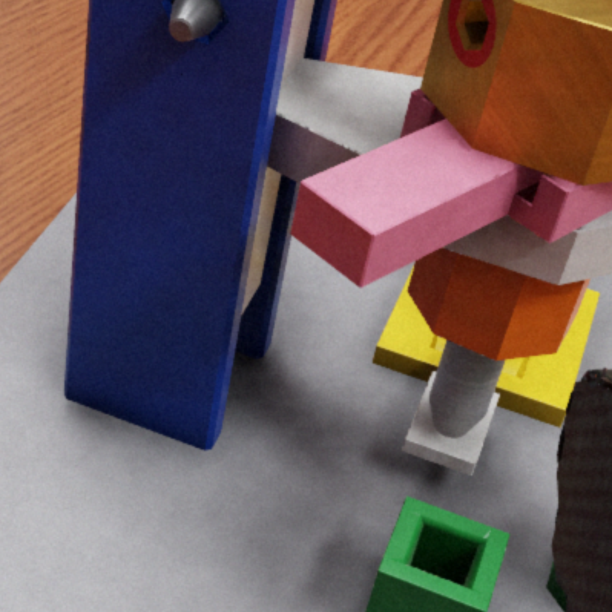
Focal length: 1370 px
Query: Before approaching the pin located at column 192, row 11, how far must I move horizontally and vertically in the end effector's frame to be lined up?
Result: right 0.008m / down 0.016m
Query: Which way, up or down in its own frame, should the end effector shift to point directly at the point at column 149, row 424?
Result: down
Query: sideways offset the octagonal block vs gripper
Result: right 0.065m
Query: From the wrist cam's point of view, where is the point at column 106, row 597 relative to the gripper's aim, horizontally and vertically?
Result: left 0.007m / down 0.123m
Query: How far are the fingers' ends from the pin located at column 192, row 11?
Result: roughly 0.145m
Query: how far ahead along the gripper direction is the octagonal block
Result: roughly 0.123m
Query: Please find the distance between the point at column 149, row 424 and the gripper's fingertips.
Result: roughly 0.202m
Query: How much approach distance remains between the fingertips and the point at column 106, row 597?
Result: roughly 0.123m
